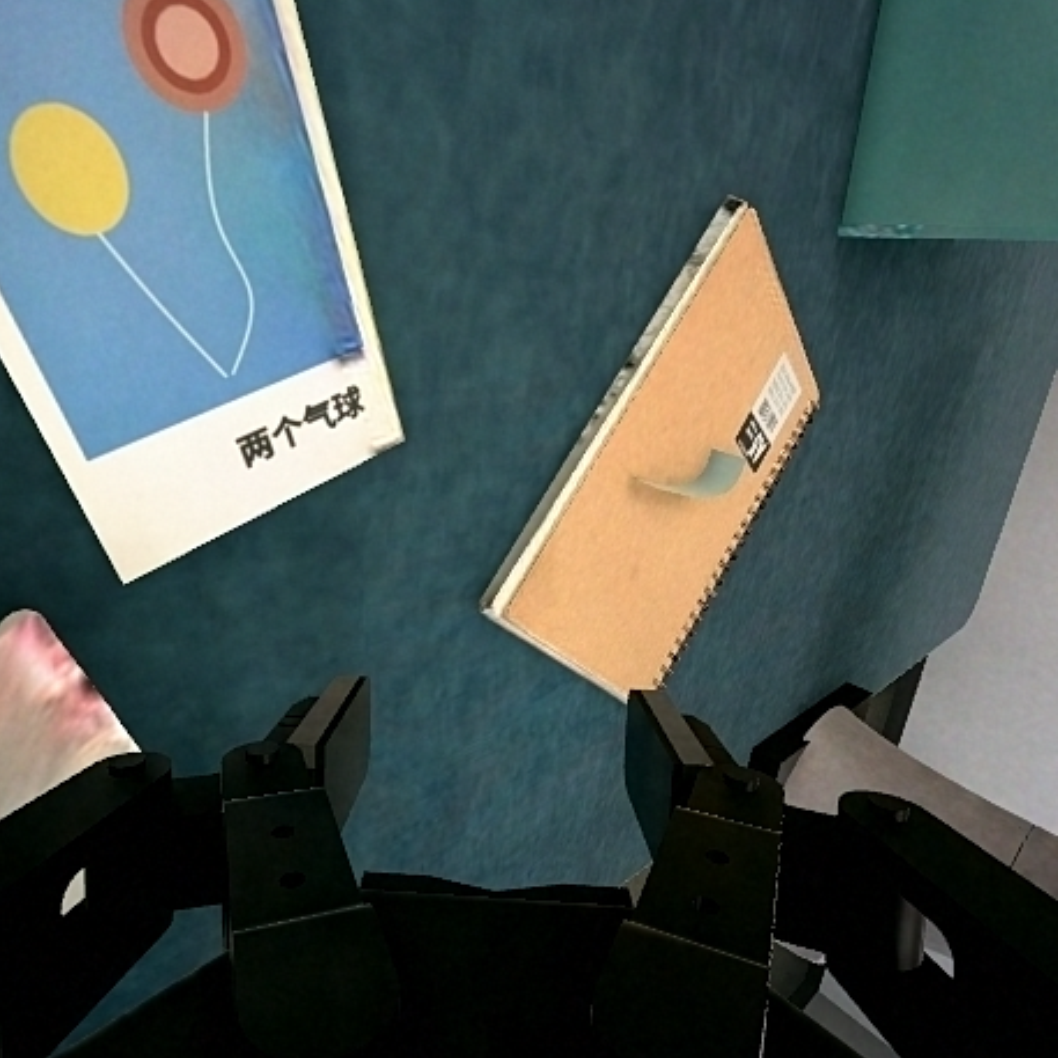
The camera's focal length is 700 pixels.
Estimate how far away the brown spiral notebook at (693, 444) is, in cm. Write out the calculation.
Physical span: about 21.4 cm
Endpoints: (560, 663), (784, 296)
Apparent span = sqrt((784 - 560)^2 + (663 - 296)^2) = 430 px
Depth = focal length * physical span / apparent span = 700 * 21.4 / 430 = 34.8 cm
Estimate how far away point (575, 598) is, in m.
0.312
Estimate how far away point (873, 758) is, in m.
0.534
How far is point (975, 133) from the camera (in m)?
0.328
